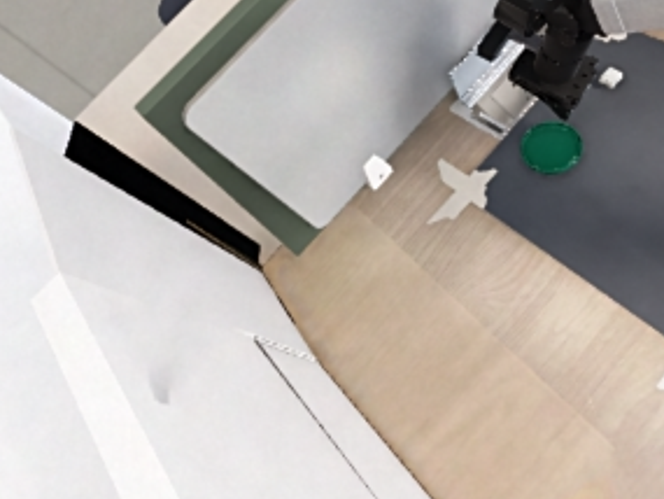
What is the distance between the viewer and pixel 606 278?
72.5 cm

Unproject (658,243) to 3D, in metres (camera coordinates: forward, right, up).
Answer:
(0.712, 0.452, 0.011)

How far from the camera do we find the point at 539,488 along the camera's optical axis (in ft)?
2.256

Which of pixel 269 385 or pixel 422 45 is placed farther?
pixel 422 45

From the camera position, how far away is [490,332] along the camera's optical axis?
30.11 inches

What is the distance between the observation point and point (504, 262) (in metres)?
0.786

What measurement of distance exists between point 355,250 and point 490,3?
1.540ft

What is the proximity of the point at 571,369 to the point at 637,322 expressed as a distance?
105 millimetres

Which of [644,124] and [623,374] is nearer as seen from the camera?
[623,374]

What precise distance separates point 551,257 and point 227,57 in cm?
53.1

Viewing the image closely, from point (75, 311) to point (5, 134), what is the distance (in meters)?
0.630

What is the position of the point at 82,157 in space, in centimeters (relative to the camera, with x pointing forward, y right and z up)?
(59.7, -28.3, 10.8)

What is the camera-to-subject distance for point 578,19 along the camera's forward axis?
522 millimetres

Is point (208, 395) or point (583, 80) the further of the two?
point (583, 80)

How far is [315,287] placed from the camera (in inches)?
35.20

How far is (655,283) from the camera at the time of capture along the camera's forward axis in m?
0.700

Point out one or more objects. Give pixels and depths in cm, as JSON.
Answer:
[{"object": "large white box", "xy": [150, 339], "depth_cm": 44.8}, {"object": "round green tray", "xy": [539, 143], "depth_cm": 81.7}]

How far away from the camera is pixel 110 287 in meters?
0.465
